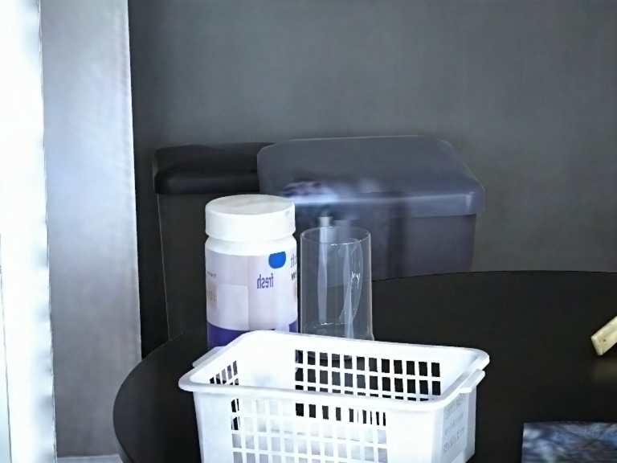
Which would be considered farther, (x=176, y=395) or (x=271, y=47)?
(x=271, y=47)

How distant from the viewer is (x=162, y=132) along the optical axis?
436.7cm

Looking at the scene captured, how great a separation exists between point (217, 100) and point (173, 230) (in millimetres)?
370

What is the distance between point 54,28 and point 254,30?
68.4cm

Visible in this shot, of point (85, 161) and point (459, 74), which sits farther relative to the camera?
point (459, 74)

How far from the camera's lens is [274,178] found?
3760 millimetres

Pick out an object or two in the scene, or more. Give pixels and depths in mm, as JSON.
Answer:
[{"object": "light wooden utensil", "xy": [599, 339], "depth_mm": 2453}, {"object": "clear mug", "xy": [342, 305], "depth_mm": 2439}, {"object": "white plastic basket", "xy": [267, 422], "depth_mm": 2038}]

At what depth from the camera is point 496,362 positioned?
8.013 feet

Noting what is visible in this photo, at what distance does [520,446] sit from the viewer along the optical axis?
2164mm

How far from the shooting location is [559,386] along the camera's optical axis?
2.353m

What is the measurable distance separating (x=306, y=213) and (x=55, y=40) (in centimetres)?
58.5

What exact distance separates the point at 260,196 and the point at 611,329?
1.533ft

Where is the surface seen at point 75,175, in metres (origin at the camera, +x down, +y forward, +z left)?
(-0.107, 3.825, 0.446)

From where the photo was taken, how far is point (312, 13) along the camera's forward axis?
433.2 centimetres

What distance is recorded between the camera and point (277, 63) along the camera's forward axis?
4353mm

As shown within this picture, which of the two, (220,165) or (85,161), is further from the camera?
(220,165)

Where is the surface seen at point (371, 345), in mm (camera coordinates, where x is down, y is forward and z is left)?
(123, 2157, -68)

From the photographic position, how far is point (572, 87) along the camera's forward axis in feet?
14.526
